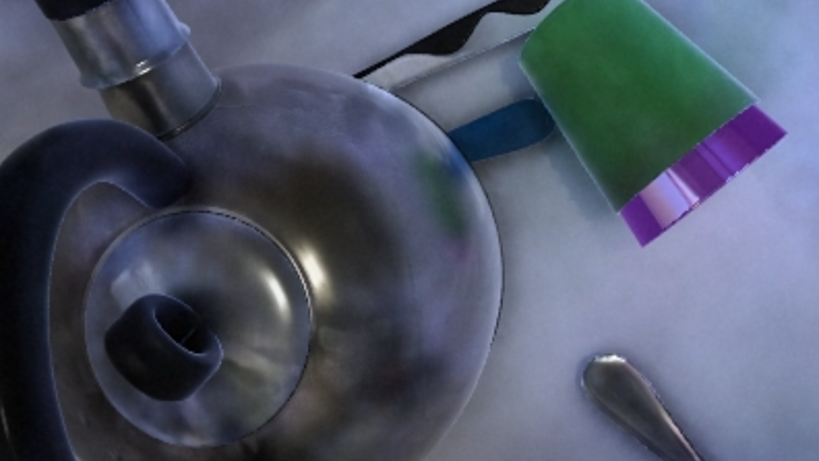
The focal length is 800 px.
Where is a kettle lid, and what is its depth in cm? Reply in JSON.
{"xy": [228, 342], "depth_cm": 24.8}
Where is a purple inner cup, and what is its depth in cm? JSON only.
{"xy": [700, 182], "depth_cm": 30.5}
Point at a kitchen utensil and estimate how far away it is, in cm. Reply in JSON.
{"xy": [447, 46], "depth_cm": 38.5}
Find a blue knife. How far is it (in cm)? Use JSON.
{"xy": [507, 127], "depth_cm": 37.9}
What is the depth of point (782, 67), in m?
0.34
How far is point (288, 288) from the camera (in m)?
0.25
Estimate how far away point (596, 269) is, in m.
0.38
